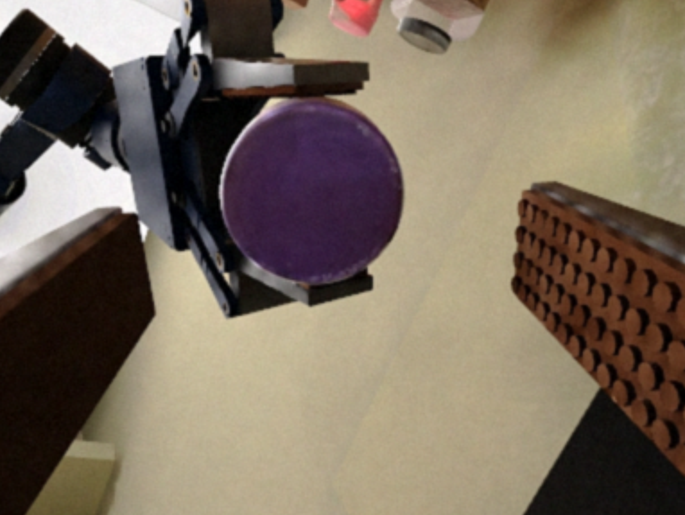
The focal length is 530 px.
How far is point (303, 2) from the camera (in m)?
1.220
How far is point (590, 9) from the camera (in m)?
0.623
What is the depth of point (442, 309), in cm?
71.5
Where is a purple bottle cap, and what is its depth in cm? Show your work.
Location: (320, 221)
Edges: (246, 125), (378, 257)
Size in pixels = √((378 − 246)² + (257 − 125)²) = 187 px
True size ≈ 4.7 cm
Depth = focal length × true size ÷ size in pixels = 530 × 4.7 ÷ 187 = 13.3 cm
